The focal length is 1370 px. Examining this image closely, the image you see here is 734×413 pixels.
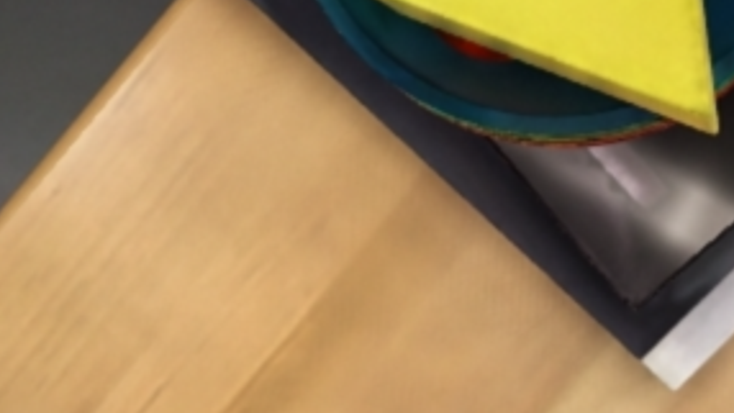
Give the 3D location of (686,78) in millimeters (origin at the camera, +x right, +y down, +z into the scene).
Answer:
(59, -24, 249)

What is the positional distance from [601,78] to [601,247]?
117mm

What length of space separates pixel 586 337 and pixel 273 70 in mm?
128

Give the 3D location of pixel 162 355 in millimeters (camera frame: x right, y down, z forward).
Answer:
(-63, 46, 440)

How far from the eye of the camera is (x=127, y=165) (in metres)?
0.445

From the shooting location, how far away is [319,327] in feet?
1.410

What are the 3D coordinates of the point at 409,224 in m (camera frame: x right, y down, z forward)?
(0.013, 0.006, 0.425)

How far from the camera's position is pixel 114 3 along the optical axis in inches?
60.96

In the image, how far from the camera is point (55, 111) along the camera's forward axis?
5.099 ft

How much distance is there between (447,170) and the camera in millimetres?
404

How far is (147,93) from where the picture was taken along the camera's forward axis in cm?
44.5

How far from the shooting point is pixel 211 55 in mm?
441

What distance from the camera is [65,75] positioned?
1.554m

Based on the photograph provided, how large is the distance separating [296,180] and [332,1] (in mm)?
137

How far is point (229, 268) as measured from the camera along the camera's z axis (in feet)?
1.433
